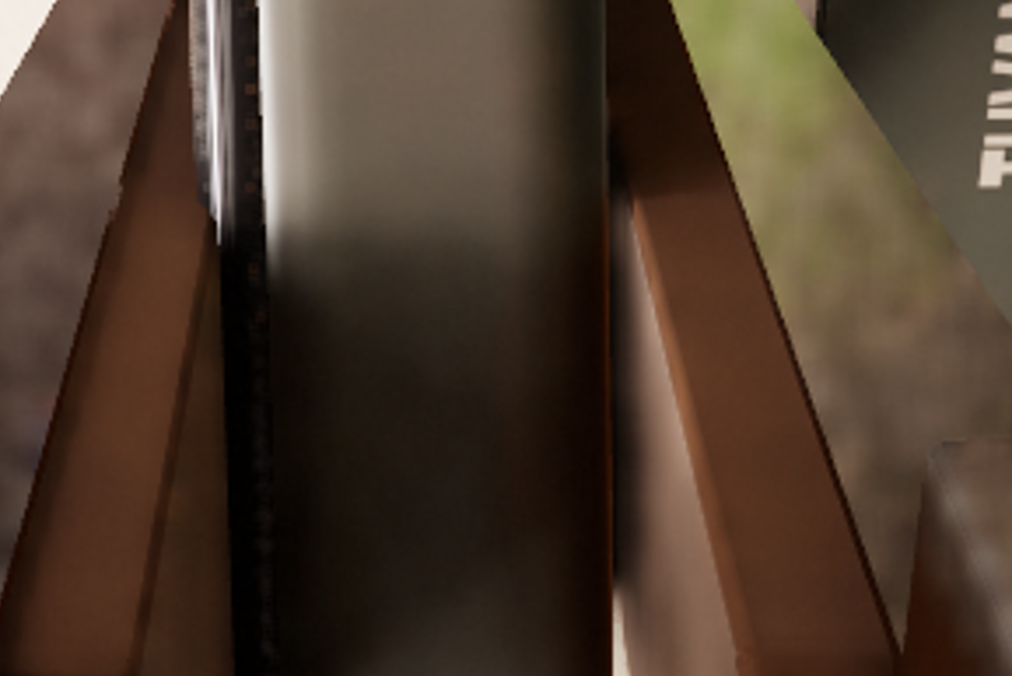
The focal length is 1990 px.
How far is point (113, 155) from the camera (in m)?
0.060
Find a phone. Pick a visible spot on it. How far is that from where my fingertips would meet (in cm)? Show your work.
Where the fingertips would meet: pixel (418, 106), depth: about 8.3 cm
Phone: pixel (428, 590), depth: about 5.8 cm
Ahead = object depth - fingertip depth = 5.8 - 8.3 = -2.5 cm
Right of the fingertips: about 0.0 cm
Down from the fingertips: about 1.6 cm
Straight-line distance = sqrt(ahead^2 + right^2 + down^2) = sqrt((-2.5)^2 + 0.0^2 + 1.6^2) = 3.0 cm
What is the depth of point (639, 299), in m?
0.056
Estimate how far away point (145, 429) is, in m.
0.048
